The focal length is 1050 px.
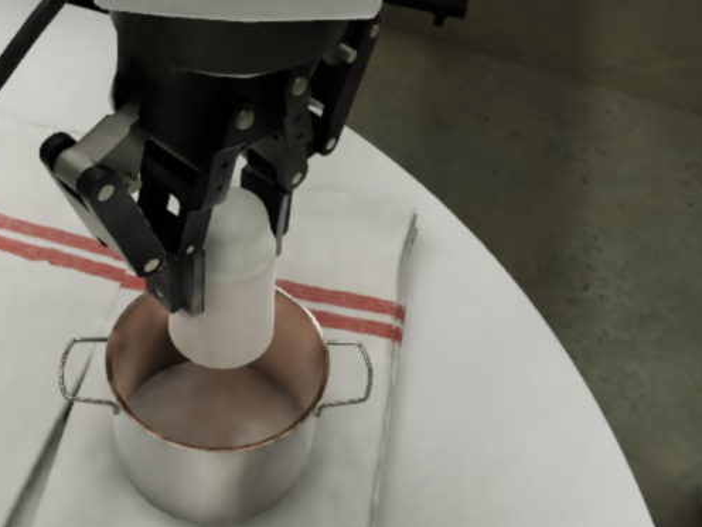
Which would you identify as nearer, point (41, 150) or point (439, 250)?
point (41, 150)

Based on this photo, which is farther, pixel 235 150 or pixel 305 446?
pixel 305 446

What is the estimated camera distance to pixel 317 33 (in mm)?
294

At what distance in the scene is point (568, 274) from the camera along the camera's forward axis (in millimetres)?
1577

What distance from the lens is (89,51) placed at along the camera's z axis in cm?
67.9

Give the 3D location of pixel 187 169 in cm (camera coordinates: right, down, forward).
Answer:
(-5.4, -3.1, 34.6)

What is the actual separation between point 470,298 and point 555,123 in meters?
1.299

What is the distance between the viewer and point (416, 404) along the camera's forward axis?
1.714 feet

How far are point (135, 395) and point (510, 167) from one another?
130.0cm

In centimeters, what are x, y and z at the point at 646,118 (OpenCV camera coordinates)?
(52.0, -25.6, 185.9)

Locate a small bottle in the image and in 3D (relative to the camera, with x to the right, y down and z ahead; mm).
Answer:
(228, 310), at (-46, 18, 392)

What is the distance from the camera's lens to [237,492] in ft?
1.437

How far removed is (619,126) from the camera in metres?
1.833

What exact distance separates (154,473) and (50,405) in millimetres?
80

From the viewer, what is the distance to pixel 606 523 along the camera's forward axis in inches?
19.34

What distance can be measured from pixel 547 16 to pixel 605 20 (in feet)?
0.384

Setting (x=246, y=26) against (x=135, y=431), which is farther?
(x=135, y=431)

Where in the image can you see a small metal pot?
(232, 499)

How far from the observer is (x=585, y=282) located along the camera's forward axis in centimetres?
157.0
